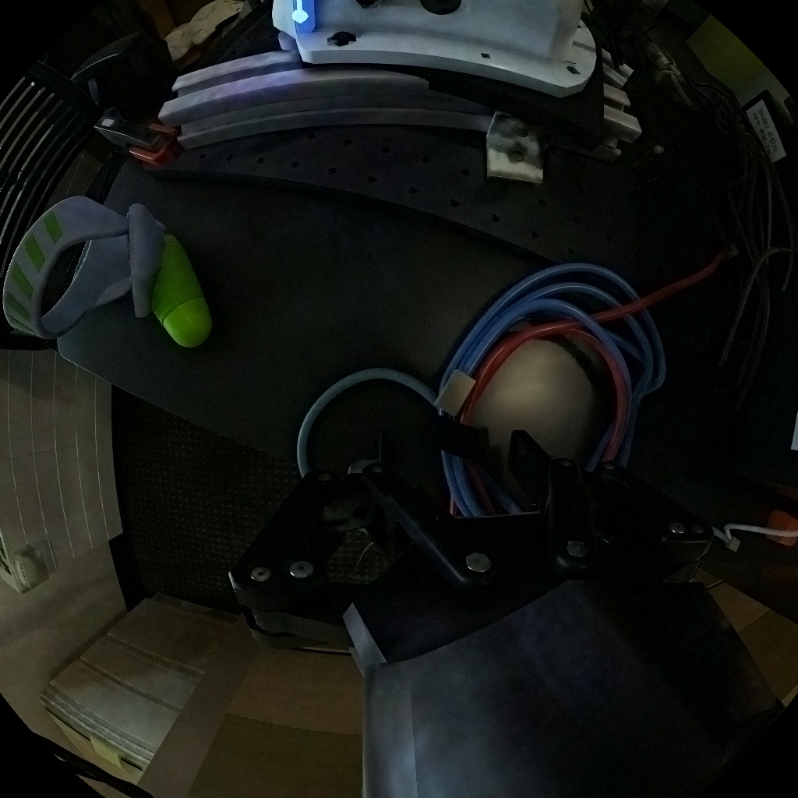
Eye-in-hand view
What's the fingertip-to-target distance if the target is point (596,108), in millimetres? Point (596,108) is 216 mm away.
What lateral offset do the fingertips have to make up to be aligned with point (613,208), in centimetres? 12.1 cm right, roughly.
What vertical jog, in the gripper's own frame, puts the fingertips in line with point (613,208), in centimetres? Go 14.6 cm up.
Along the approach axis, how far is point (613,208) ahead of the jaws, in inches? I'd say 1.8 in.
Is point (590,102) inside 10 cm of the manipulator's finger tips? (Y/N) N.
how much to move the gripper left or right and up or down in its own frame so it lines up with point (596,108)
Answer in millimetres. Shift 88 mm right and 197 mm up.
